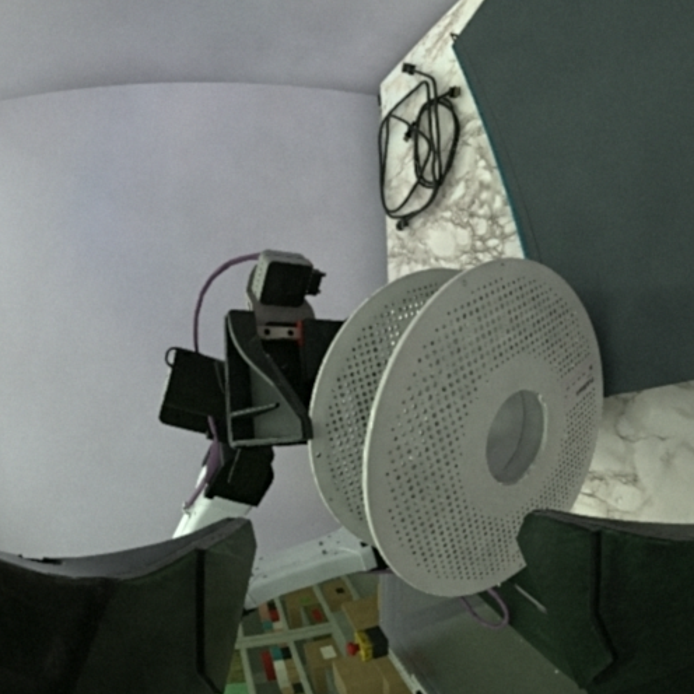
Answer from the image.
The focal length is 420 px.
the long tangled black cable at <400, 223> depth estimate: 66.9 cm.
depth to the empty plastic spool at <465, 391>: 19.4 cm.
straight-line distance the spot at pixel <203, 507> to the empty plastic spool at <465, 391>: 32.9 cm.
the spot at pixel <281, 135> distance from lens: 72.0 cm.
